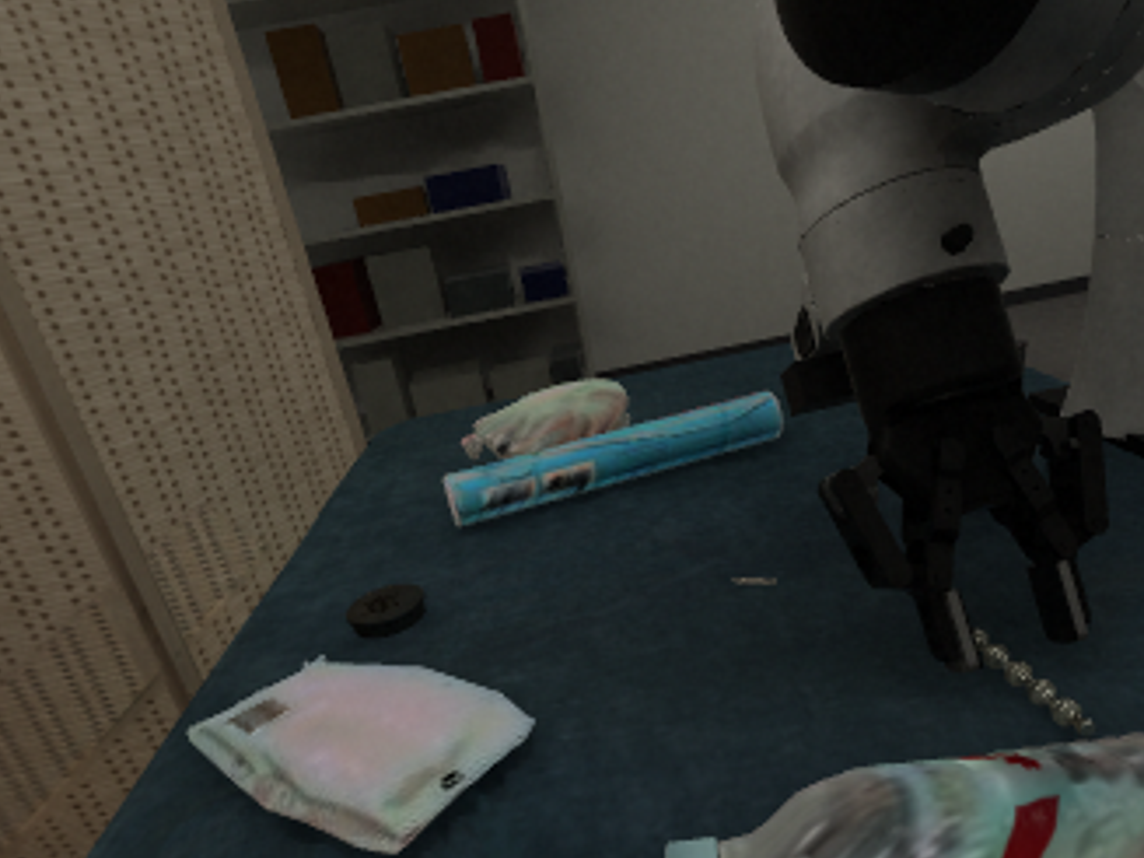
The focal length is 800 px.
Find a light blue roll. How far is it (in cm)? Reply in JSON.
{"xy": [474, 495], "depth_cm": 65.9}
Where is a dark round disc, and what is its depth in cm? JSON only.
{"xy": [404, 607], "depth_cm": 53.2}
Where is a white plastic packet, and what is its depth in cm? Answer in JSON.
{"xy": [320, 719], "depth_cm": 40.1}
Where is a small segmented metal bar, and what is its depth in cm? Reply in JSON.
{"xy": [1040, 695], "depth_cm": 35.9}
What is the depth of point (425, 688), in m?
0.425
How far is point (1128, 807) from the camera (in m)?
0.233
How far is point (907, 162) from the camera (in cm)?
35.1
